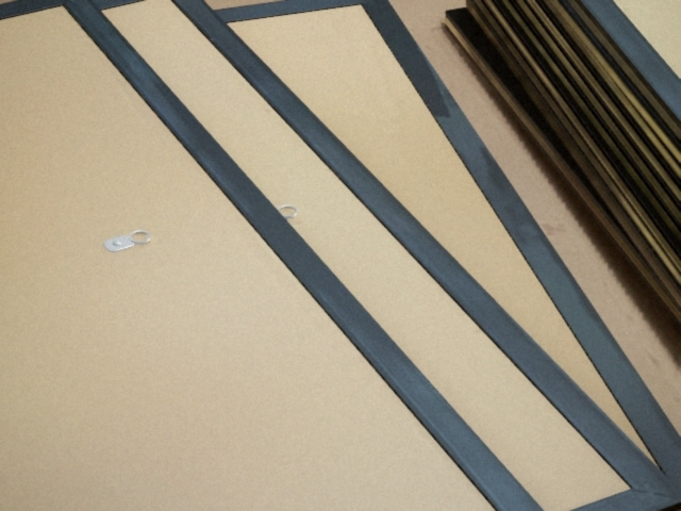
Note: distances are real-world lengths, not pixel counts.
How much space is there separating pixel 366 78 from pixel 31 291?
318 mm

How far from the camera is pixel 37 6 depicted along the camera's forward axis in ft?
4.319

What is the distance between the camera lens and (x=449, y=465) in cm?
94.3

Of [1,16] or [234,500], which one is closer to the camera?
[234,500]

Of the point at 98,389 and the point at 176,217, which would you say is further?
the point at 176,217

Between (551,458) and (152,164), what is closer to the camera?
(551,458)

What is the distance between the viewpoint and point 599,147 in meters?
1.186

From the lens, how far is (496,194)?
1174mm

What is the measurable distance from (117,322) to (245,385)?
0.279 feet

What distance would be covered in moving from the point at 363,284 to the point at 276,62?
268mm

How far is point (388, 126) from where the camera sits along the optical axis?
1240 mm

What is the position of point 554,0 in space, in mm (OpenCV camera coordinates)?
(128, -153, 1225)

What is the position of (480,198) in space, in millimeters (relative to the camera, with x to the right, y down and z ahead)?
(80, -33, 1173)

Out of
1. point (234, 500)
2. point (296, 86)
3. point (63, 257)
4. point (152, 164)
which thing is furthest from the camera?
point (296, 86)

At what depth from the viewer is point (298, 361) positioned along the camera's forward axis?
1009 millimetres

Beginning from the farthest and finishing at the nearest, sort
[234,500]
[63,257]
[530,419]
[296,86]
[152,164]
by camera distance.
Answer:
1. [296,86]
2. [152,164]
3. [63,257]
4. [530,419]
5. [234,500]

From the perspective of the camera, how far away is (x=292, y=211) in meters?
1.141

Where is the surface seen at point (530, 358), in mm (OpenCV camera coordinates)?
(95, 52, 1027)

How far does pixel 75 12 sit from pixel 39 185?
20.5 cm

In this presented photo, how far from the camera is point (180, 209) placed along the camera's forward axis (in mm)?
1122

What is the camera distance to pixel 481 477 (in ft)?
3.065

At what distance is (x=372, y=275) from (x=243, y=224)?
0.256ft

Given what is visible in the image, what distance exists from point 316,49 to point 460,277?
286 millimetres
